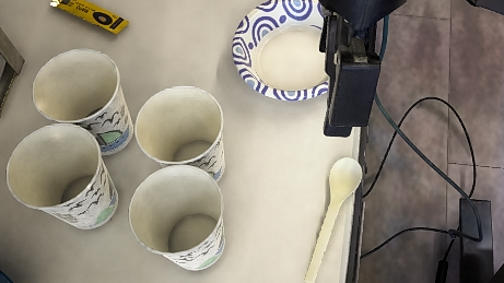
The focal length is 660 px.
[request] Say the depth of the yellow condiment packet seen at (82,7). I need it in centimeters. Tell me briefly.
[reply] Looks like 85.5 centimetres.
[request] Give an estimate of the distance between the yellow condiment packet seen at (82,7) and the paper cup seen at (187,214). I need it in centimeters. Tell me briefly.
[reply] The distance is about 32.6 centimetres.
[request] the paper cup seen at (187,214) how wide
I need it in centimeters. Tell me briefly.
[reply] 8.7 centimetres
